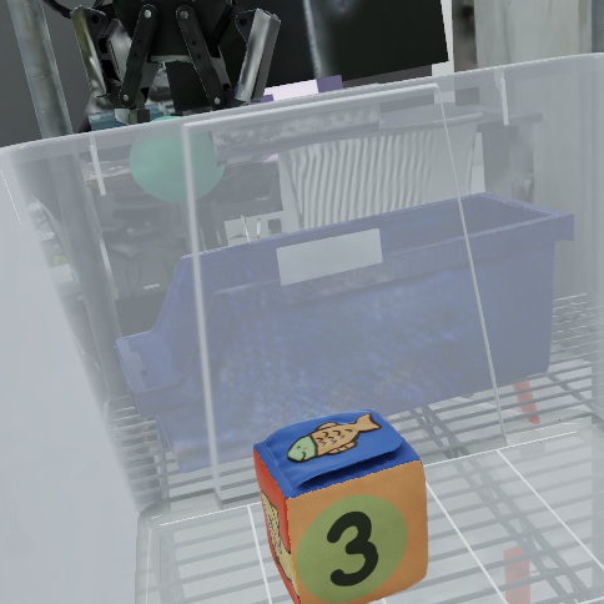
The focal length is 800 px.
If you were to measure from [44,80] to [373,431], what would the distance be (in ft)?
1.372

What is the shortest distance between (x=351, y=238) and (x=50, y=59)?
0.312 metres

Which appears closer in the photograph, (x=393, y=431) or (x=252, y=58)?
(x=393, y=431)

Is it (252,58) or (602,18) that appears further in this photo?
(602,18)

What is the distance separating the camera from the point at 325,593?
0.400m

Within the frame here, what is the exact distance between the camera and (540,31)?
7.573ft

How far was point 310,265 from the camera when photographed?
0.519 m

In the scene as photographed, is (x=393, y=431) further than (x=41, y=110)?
No

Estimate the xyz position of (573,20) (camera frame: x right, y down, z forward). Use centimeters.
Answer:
(70.4, -72.5, 213.1)

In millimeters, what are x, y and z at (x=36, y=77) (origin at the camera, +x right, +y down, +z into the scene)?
(-211, -177, 662)

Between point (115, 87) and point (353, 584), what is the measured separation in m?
0.379

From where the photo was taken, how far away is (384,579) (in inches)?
16.20

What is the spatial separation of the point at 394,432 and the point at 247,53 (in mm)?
280

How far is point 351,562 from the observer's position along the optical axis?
39.9 centimetres

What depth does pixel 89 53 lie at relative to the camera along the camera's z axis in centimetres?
57.2

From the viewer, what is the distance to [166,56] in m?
0.567

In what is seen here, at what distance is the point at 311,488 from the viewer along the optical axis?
0.392m
